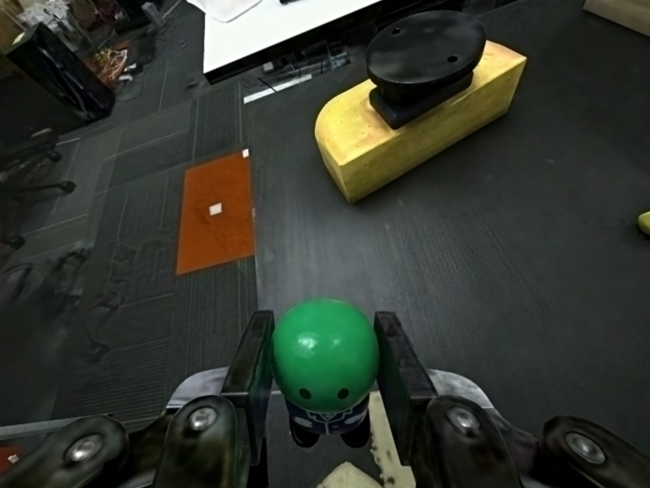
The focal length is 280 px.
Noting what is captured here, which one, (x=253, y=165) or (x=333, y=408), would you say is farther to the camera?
(x=253, y=165)

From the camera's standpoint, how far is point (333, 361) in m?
0.07

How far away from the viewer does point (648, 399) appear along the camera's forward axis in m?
0.14

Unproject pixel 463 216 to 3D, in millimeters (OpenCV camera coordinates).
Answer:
(97, -20, 206)

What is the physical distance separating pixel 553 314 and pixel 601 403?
0.147 ft

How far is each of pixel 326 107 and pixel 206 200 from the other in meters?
1.25

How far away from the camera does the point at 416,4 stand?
53.7 cm

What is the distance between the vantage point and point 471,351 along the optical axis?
0.17 meters

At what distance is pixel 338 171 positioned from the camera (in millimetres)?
204

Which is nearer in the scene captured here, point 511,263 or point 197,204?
point 511,263

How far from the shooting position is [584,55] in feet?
0.80

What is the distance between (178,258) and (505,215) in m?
1.28

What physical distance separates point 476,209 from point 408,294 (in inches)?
3.13

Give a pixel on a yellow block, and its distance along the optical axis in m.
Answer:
[449, 82], 0.163 m

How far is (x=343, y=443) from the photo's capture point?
16.2 centimetres

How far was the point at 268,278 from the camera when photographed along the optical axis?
220mm

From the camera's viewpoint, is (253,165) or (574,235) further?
(253,165)

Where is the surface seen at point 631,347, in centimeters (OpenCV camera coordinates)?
(15.8, 5.4, 15.4)

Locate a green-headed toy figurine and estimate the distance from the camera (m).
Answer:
(321, 386), 0.073 m
